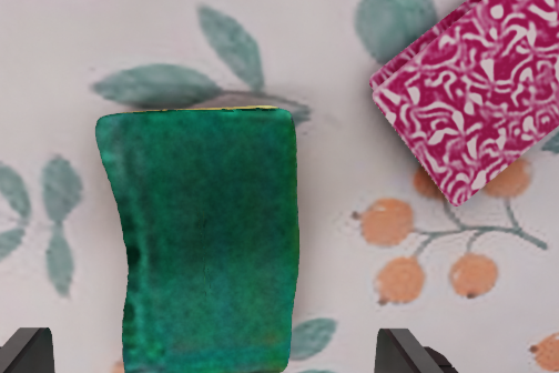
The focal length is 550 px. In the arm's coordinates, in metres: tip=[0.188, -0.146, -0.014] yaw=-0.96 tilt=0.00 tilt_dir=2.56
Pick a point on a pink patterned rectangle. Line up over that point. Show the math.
Pink patterned rectangle: pixel (539, 42)
Going straight down, the gripper lands at: (218, 293)
Offset right in the picture ≈ 0.118 m
Offset up in the picture ≈ 0.091 m
Picture right, in the arm's axes = (cos(yaw), sin(yaw)) = (cos(-0.96), sin(-0.96)) = (0.574, -0.819)
Picture up, in the arm's axes = (-sin(yaw), cos(yaw)) = (0.819, 0.574)
Move = offset right * picture right + offset up * picture up = 0.118 * (0.574, -0.819) + 0.091 * (0.819, 0.574) = (0.142, -0.044) m
Goal = tip + move = (0.188, -0.146) + (0.142, -0.044) = (0.330, -0.190) m
Length of the move = sqrt(0.142^2 + (-0.044)^2) = 0.149 m
Lined up already (within 0.02 m)? 0.149 >= 0.02, so no
